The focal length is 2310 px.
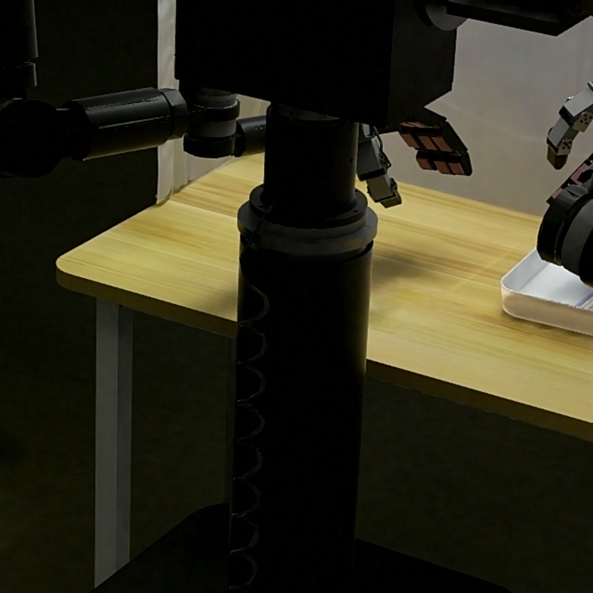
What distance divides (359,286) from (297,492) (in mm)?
287

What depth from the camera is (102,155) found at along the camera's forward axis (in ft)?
9.62

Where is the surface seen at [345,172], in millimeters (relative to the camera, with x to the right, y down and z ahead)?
(60, -152, 2826)

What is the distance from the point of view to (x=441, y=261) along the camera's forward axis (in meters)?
3.40

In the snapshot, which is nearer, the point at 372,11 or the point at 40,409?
the point at 372,11

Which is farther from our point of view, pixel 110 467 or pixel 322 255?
pixel 110 467

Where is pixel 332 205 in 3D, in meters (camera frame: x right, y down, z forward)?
(0.044, -0.112, 2.832)

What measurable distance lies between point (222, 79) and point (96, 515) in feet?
3.17

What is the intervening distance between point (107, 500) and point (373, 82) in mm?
1057

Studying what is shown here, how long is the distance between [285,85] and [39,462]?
177.0cm

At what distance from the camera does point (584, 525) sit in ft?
13.83

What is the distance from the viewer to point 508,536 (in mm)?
4166

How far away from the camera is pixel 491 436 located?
4.52m

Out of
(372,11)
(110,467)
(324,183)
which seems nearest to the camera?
(372,11)

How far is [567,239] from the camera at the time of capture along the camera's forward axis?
2720 mm

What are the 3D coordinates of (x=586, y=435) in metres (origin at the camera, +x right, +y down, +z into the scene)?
(0.373, 0.179, 2.959)

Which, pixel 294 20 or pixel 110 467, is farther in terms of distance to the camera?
pixel 110 467

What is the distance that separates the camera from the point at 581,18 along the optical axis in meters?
2.63

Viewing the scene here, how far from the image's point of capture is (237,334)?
2.94 m

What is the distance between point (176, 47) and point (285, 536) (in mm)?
655

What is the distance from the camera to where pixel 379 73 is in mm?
2664

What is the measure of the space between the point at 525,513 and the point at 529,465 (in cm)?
18.8

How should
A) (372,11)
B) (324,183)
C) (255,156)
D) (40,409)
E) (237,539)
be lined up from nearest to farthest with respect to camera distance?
(372,11), (324,183), (237,539), (255,156), (40,409)
